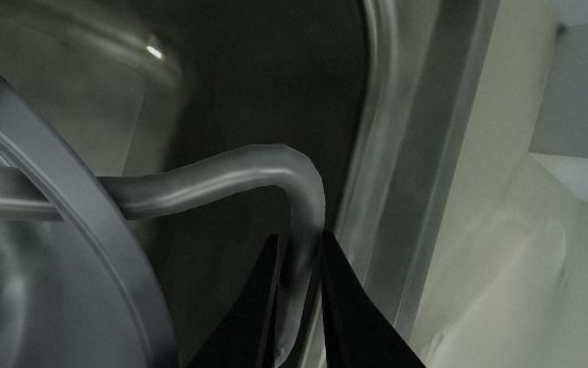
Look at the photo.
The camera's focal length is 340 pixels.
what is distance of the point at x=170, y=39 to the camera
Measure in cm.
24.7 centimeters
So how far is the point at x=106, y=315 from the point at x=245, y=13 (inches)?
6.3 inches
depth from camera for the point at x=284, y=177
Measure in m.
0.085 meters
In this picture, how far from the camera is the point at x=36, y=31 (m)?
0.215 meters
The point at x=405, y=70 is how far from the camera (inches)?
6.2 inches
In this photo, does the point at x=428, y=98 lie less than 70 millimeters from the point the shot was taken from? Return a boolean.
False
